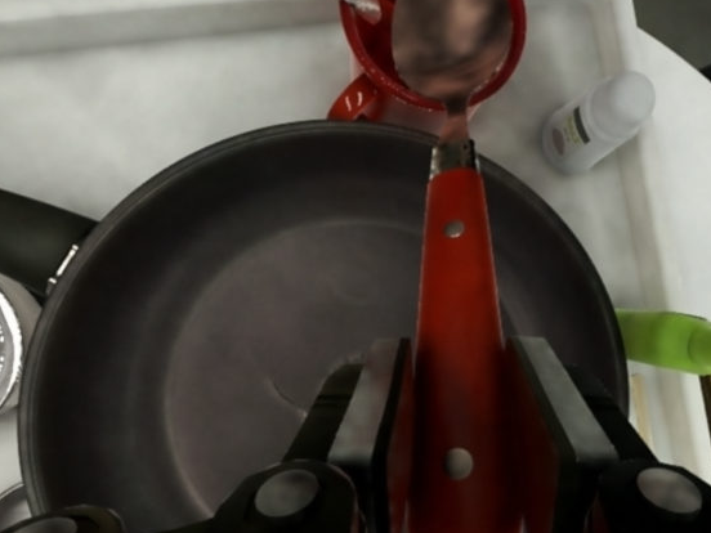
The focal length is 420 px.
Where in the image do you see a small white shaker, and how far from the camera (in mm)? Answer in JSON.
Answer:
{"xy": [617, 116], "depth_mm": 218}

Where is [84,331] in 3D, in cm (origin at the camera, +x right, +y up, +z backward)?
(-12.8, -3.6, -24.0)

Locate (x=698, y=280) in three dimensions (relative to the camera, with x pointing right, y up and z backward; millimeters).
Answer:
(270, -10, -281)

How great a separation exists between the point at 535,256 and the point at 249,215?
17.5cm

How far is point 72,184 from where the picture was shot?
0.288m

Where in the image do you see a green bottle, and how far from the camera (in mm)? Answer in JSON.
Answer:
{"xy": [680, 339], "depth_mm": 187}

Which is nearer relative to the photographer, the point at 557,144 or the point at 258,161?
the point at 258,161

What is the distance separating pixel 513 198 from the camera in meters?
0.231

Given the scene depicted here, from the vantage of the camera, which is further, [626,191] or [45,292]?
[626,191]

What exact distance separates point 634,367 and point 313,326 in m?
0.234

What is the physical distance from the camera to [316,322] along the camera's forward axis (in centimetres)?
27.3

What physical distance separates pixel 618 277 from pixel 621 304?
20 millimetres

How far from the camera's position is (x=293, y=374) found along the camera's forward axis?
0.271 meters

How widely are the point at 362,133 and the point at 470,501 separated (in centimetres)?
20.0

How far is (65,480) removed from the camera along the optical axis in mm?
229

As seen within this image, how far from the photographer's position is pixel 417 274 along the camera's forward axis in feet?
0.902

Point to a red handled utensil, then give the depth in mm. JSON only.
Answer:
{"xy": [464, 328], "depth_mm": 76}

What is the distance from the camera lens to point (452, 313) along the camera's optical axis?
7.9 cm

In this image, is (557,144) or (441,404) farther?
(557,144)

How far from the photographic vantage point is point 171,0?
0.266 metres
